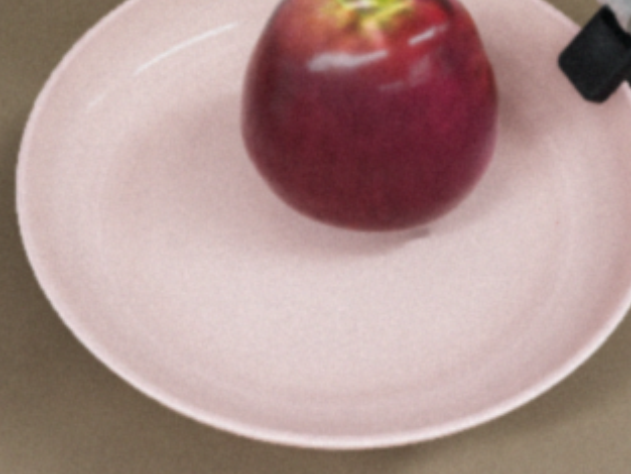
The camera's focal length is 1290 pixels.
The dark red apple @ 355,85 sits 352 millimeters from the camera.
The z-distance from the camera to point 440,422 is 360 millimeters.
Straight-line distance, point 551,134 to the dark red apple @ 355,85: 105 millimeters.
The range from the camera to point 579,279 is 396 millimeters.
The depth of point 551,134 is 432 millimeters.
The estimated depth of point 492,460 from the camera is 410 millimeters.
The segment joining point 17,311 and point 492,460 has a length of 165 millimeters.
